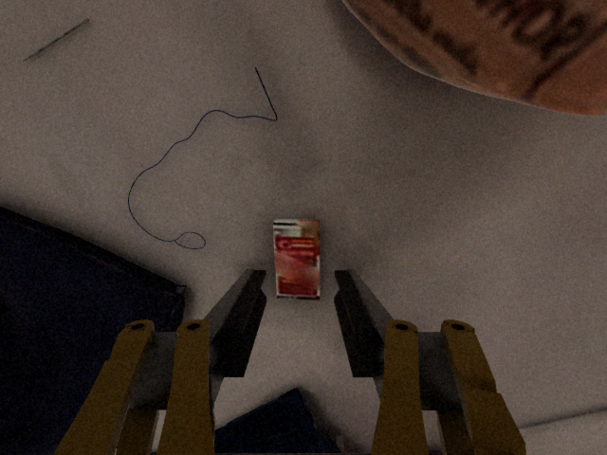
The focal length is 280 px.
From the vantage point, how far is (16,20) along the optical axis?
121 millimetres

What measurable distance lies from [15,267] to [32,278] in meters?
0.01

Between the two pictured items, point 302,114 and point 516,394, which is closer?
point 302,114

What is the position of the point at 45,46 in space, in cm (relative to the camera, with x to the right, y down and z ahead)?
(-11.4, -8.0, 12.4)

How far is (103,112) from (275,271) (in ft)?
0.42

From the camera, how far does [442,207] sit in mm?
163

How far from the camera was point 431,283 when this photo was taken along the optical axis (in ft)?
0.62

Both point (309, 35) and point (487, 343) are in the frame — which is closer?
point (309, 35)

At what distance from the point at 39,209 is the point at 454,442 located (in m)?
0.23

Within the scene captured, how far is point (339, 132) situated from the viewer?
14.3 centimetres

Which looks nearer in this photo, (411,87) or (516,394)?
(411,87)

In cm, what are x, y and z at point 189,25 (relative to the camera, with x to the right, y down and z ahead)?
(-5.0, -8.8, 12.1)

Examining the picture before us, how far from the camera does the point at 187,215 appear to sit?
6.52 inches

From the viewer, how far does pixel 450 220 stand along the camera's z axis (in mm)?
167

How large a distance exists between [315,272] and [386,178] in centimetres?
7.3

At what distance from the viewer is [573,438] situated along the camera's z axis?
0.830 feet

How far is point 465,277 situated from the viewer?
0.19m
